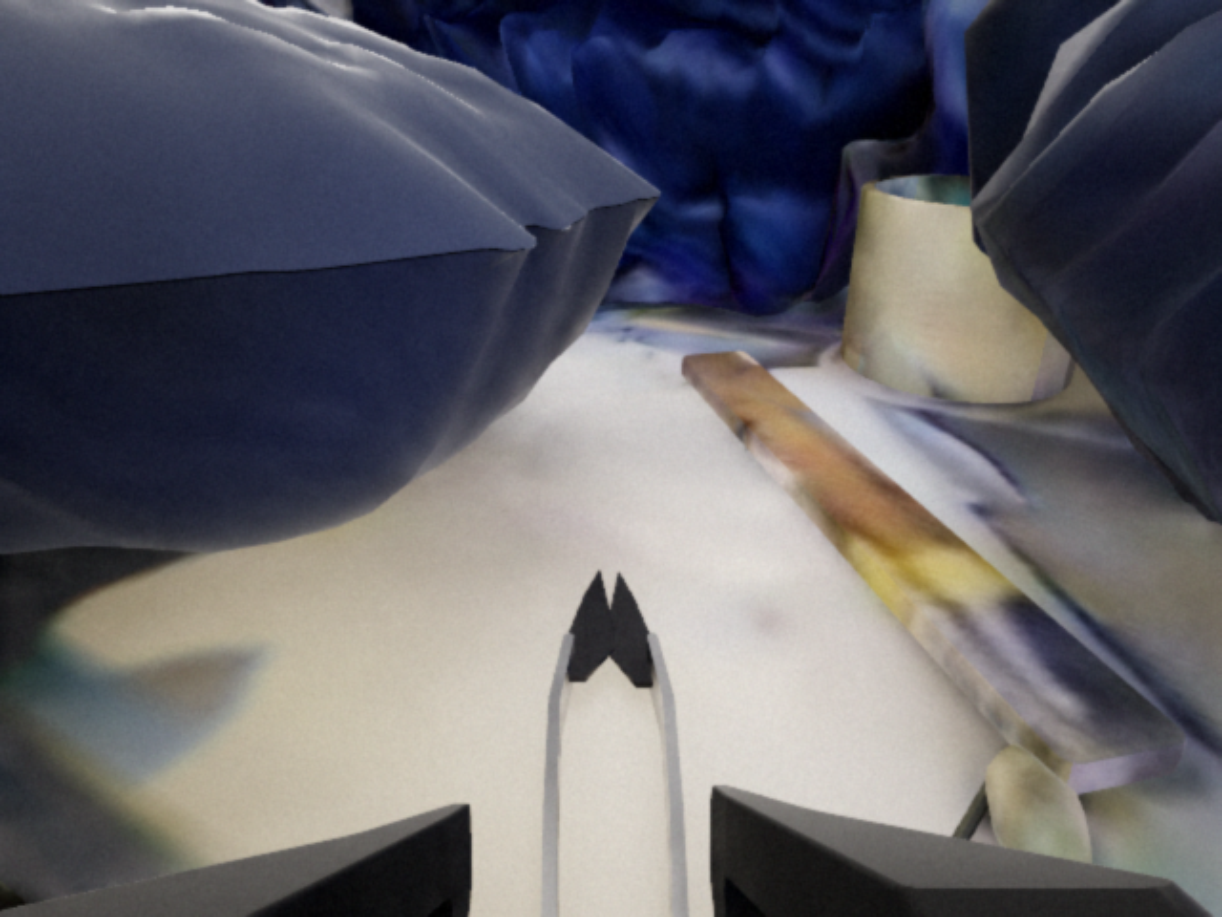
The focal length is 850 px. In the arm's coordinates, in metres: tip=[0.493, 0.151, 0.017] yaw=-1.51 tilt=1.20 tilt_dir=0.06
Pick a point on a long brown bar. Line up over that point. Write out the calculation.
Long brown bar: at (1123, 744)
Where the gripper would land: (590, 908)
Offset right in the picture ~ 0.093 m
Offset up in the picture ~ 0.025 m
Picture right, in the arm's axes = (cos(yaw), sin(yaw)) = (cos(-1.51), sin(-1.51)) = (0.061, -0.998)
Picture up, in the arm's axes = (-sin(yaw), cos(yaw)) = (0.998, 0.061)
Move = offset right * picture right + offset up * picture up = 0.093 * (0.061, -0.998) + 0.025 * (0.998, 0.061) = (0.031, -0.091) m
New position = tip + move = (0.493, 0.151) + (0.031, -0.091) = (0.524, 0.060) m
Length of the move = sqrt(0.031**2 + (-0.091)**2) = 0.096 m
Already lined up (within 0.02 m)? 0.096 >= 0.02, so no
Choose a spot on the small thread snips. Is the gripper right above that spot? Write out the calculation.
Small thread snips: at (623, 621)
Where the gripper would land: (590, 908)
Offset right in the picture ~ 0.006 m
Offset up in the picture ~ 0.065 m
Picture right, in the arm's axes = (cos(yaw), sin(yaw)) = (cos(-1.51), sin(-1.51)) = (0.061, -0.998)
Picture up, in the arm's axes = (-sin(yaw), cos(yaw)) = (0.998, 0.061)
Move = offset right * picture right + offset up * picture up = 0.006 * (0.061, -0.998) + 0.065 * (0.998, 0.061) = (0.065, -0.002) m
New position = tip + move = (0.493, 0.151) + (0.065, -0.002) = (0.558, 0.149) m
Length of the move = sqrt(0.065**2 + (-0.002)**2) = 0.065 m
Lined up (within 0.02 m)? 0.065 >= 0.02, so no
